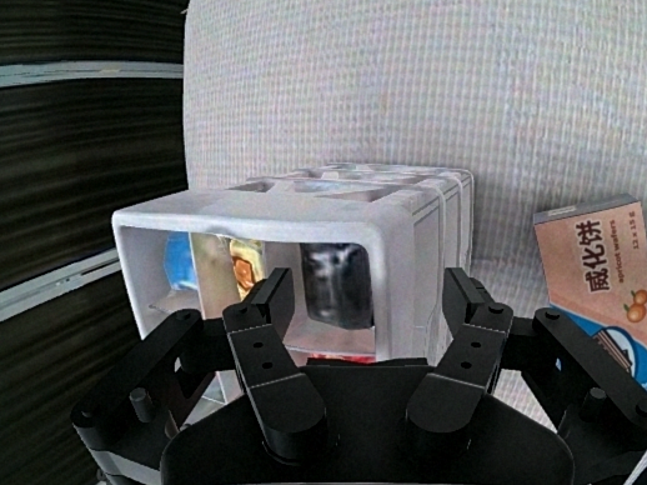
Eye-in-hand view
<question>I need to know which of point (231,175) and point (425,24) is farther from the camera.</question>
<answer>Point (231,175).</answer>
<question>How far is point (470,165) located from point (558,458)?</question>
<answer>About 29.0 centimeters.</answer>
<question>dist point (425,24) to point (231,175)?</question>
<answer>About 30.6 centimeters.</answer>
